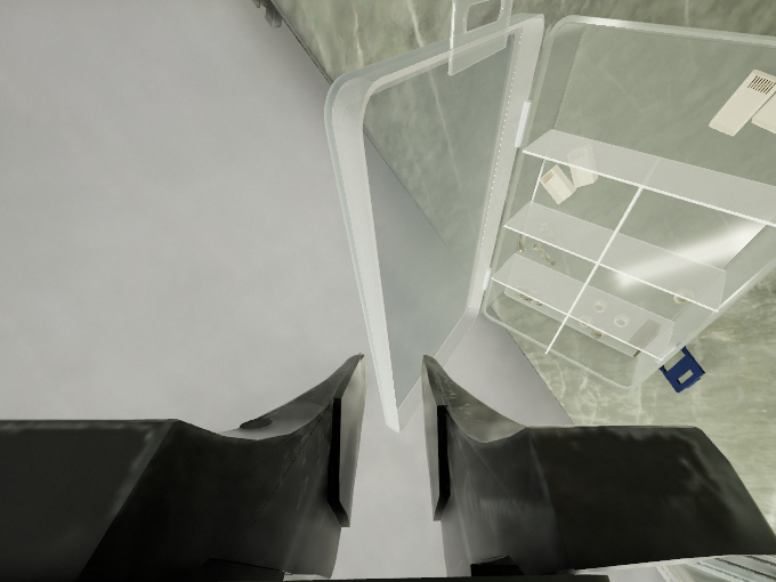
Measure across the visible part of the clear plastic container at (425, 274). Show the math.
True span ≈ 23.9 cm
Edge pixels: (582, 16), (636, 387)
Apparent span = sqrt((636 - 582)^2 + (387 - 16)^2) = 375 px
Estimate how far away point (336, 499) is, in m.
0.090
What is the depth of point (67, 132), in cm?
20.7
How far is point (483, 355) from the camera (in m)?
0.359
